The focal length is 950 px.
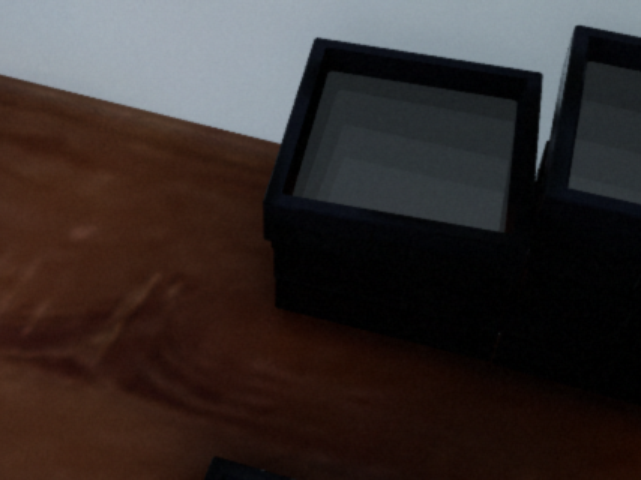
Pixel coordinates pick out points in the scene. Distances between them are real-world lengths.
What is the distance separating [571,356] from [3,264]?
233 mm

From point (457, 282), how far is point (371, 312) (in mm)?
43

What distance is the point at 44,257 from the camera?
1.315 ft

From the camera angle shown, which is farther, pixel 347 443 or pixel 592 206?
pixel 347 443

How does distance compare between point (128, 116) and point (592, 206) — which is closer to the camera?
point (592, 206)

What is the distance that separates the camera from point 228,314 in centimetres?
38.6

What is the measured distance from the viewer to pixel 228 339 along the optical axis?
37.8 cm

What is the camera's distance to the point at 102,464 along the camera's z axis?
343mm

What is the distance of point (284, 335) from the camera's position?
0.381m

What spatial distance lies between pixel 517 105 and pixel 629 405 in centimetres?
12.4

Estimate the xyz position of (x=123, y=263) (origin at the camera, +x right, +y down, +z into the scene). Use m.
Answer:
(-0.083, 0.010, 0.401)

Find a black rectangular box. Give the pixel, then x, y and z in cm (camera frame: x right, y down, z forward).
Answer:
(473, 338), at (5.9, 3.8, 36.6)

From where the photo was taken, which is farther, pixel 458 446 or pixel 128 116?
pixel 128 116

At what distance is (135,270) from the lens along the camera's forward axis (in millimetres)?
398

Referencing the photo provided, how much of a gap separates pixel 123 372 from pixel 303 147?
113mm

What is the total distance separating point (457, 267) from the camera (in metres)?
0.322

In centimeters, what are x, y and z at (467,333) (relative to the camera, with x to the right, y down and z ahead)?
(5.7, 3.6, 36.5)

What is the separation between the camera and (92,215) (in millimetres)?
416
